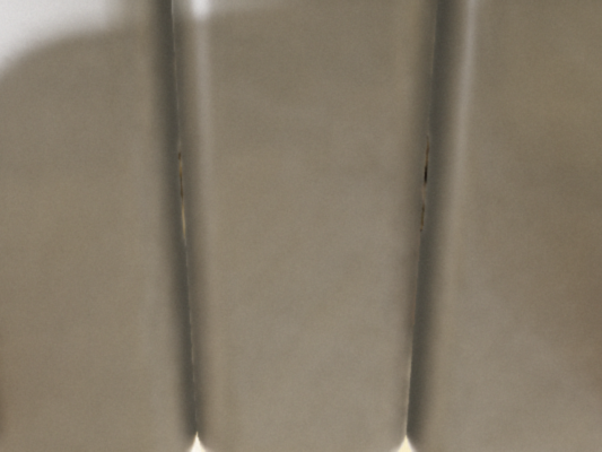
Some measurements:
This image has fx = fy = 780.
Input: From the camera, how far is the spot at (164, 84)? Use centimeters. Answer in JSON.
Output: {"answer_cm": 5.3}
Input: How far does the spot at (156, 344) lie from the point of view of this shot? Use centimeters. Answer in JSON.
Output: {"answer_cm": 6.0}
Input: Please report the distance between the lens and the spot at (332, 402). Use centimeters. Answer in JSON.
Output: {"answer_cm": 6.2}
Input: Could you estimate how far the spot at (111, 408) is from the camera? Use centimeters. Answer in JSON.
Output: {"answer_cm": 6.2}
